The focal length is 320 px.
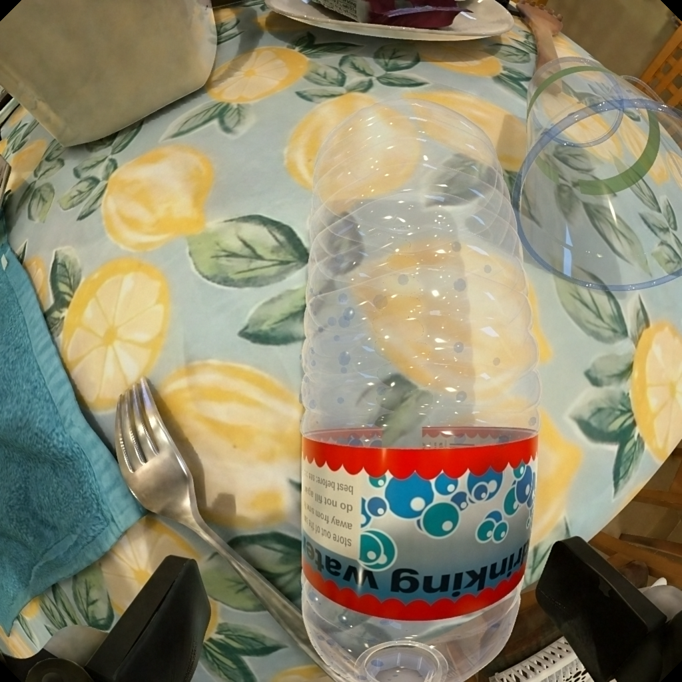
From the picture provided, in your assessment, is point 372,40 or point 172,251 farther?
point 372,40

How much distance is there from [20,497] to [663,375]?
1.198 feet

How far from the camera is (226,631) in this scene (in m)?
0.097

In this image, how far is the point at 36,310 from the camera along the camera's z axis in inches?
5.02

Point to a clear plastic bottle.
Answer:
[423, 230]

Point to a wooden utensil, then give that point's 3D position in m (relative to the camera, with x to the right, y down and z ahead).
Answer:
(545, 51), at (0.182, -0.258, 0.161)

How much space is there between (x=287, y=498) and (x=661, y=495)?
3.155 ft

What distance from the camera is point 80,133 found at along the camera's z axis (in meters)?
0.142

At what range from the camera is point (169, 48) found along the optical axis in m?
0.114

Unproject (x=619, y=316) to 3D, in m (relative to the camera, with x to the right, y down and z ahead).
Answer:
(0.143, -0.013, 0.122)

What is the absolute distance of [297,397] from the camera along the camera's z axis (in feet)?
0.387

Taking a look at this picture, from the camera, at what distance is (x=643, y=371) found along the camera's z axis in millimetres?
115

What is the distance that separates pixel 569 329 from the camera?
0.121m

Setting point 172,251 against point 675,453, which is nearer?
point 172,251

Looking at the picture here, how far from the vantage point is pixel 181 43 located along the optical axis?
116 millimetres

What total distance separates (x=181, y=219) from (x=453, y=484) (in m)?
0.157

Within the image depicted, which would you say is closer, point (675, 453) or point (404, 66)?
point (404, 66)

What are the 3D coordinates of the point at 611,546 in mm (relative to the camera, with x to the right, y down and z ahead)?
(652, 496, 466)

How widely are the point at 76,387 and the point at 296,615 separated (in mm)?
147
